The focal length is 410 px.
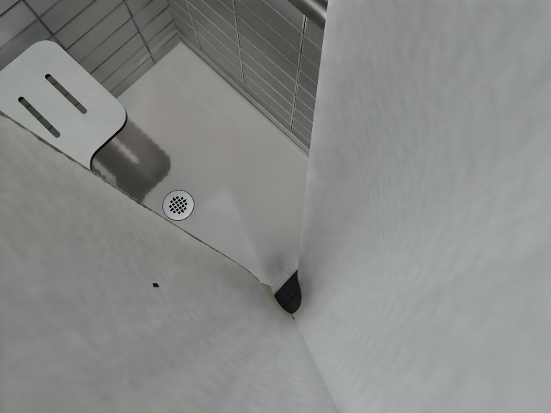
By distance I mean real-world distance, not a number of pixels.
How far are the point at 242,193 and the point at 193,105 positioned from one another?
0.395m

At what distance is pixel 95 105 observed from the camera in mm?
1062

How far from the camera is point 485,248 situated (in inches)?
2.37

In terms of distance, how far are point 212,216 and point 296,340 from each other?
127.1 centimetres

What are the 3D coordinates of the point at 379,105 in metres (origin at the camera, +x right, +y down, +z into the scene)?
(0.032, -0.031, 0.127)

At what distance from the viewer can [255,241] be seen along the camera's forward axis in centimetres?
148.3

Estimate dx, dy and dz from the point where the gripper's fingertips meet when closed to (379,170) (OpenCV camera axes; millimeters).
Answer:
(29, -33, 11)

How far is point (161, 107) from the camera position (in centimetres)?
158.4

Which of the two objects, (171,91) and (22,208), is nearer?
(22,208)

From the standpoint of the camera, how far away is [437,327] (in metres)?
0.064

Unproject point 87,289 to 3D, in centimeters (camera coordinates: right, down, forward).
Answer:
(-3.4, 1.5, 7.5)

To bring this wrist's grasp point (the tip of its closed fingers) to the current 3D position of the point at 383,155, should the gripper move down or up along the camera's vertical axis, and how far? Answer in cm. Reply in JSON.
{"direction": "up", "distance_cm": 3.7}

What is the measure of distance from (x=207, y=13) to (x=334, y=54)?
3.995 feet

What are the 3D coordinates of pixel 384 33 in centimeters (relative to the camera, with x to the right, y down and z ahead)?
(2.8, -4.4, 10.6)

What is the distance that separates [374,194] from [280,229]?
1.336 metres

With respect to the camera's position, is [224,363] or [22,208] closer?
[22,208]

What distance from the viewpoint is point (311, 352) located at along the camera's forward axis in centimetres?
19.2

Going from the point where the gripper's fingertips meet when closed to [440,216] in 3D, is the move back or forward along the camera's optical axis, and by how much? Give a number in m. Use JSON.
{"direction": "back", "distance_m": 0.047}

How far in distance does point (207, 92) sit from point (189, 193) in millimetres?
408

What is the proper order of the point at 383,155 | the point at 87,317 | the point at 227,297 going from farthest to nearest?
the point at 227,297 → the point at 383,155 → the point at 87,317

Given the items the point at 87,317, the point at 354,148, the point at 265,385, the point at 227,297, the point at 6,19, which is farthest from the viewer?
the point at 6,19

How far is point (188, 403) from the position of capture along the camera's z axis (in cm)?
6.5

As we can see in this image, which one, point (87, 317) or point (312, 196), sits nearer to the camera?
point (87, 317)

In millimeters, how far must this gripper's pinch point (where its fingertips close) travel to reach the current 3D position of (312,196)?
210

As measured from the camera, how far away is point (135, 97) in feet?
5.218

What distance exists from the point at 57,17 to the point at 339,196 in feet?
3.965

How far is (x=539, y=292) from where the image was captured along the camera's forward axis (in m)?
0.042
